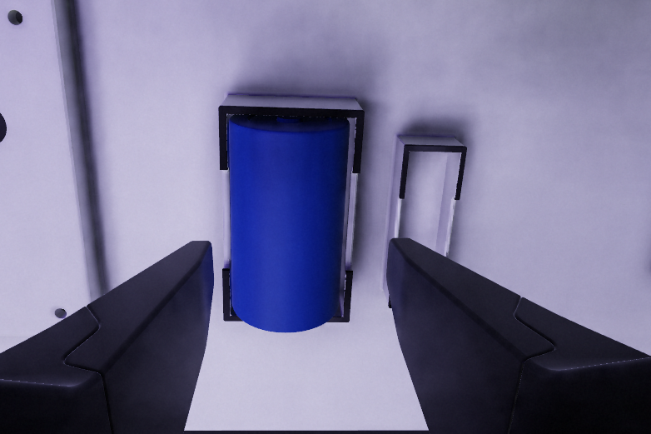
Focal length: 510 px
the point at 529,68 offset from gripper (L/R):
3 inches to the right
gap fingertips the thick blue cylinder at pixel 284,192:
1 inch
jaw tips to the point at 529,68 forward along the approach axis:
2 inches
